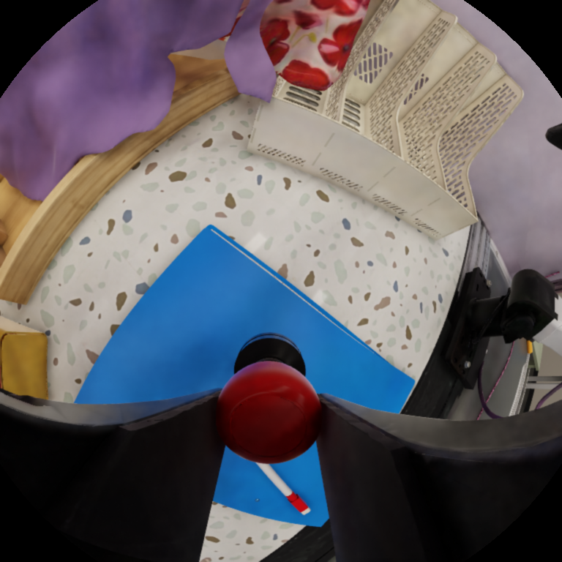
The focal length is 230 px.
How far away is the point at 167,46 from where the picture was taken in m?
0.103

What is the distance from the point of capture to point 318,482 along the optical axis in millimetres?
182

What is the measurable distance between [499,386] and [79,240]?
80.4 cm

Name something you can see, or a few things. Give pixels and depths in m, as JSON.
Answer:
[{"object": "red handled stamp", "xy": [253, 414], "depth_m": 0.060}, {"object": "white compartment organizer", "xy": [382, 186], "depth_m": 0.254}, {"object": "red capped white marker", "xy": [273, 478], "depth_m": 0.166}]

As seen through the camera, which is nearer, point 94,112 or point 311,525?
point 94,112

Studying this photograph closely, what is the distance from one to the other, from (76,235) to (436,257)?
0.496 m

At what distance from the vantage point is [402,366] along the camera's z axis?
0.258m

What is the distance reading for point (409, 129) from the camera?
31.8 cm

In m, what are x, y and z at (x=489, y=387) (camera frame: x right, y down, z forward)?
(0.450, 0.229, 0.314)

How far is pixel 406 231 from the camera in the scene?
0.303 meters

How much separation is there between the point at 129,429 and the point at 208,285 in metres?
0.186

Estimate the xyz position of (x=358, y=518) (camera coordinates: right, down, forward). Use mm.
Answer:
(15, 45, 25)

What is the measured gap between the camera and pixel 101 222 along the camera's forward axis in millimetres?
190

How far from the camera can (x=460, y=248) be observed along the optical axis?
0.348 meters

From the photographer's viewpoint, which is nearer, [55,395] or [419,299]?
[55,395]

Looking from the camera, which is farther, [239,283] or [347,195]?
[347,195]

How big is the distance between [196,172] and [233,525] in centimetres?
42.2

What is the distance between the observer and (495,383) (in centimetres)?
32.4
